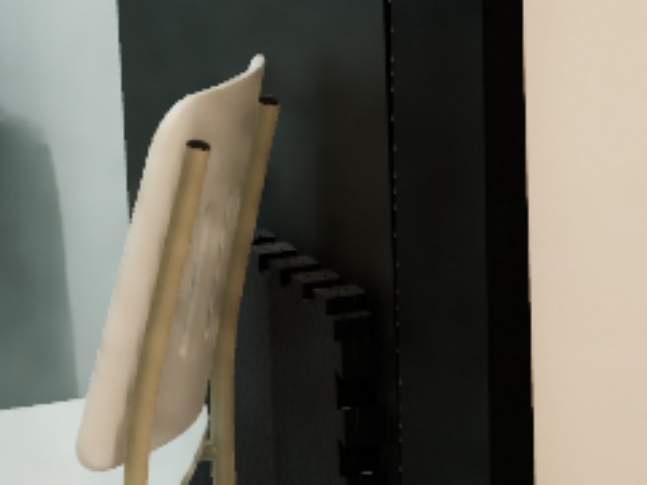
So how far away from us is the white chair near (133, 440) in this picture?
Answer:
2.60 meters
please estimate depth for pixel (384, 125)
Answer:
2.62 meters
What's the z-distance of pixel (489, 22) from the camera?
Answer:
2.44 meters
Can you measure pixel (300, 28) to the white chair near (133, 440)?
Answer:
0.43 meters
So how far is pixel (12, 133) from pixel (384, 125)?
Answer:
1.39 meters
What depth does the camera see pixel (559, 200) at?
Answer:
2.54 meters
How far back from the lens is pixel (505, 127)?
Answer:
2.47 meters
